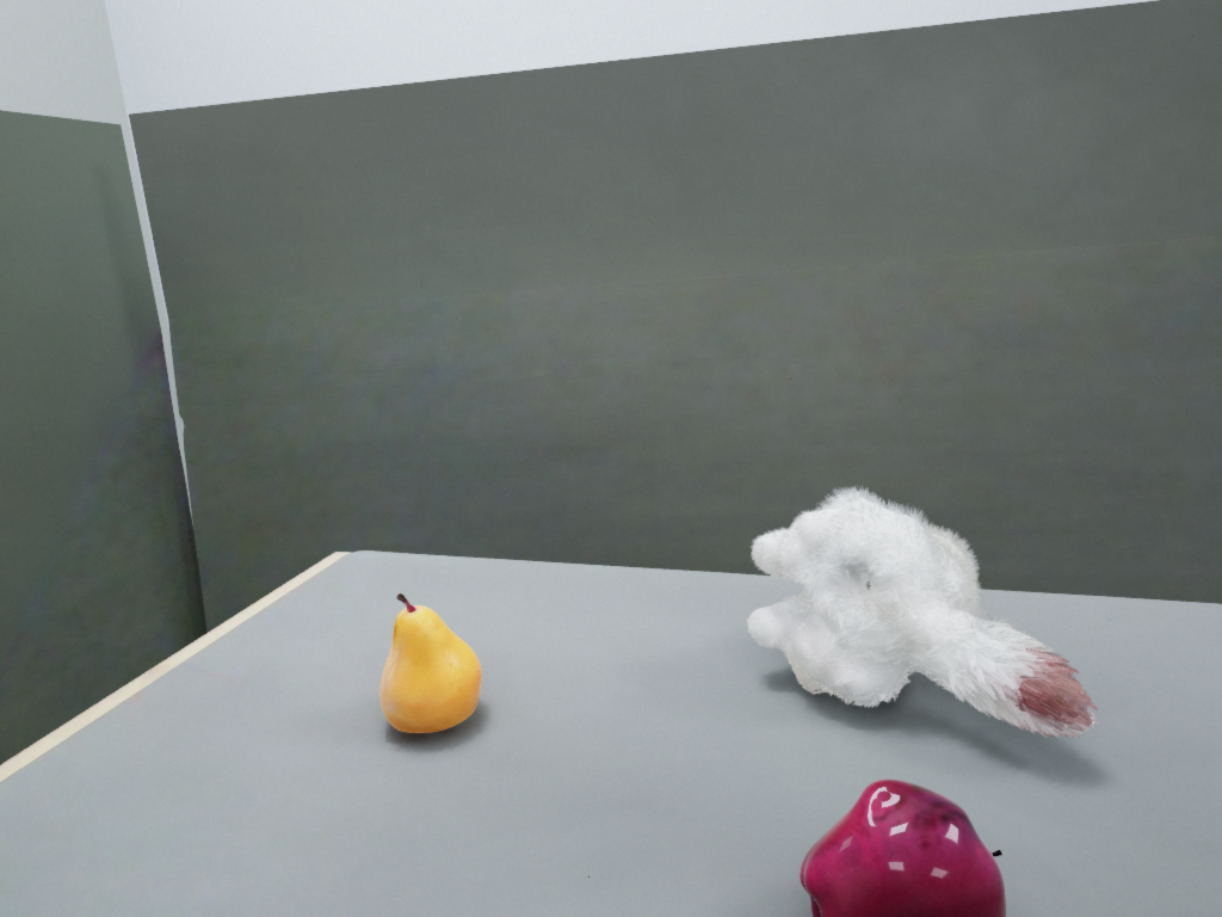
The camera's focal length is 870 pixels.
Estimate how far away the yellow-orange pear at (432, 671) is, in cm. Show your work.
Actual size ≈ 7.8 cm
Edges: (421, 732), (442, 621)
Size in the image = √((442 − 421)² + (732 − 621)²) = 113 px
Distance = focal length × actual size / size in the image = 870 × 7.8 / 113 = 60.1 cm
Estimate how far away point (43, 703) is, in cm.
101.9
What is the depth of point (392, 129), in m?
0.975
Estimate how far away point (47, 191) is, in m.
1.020
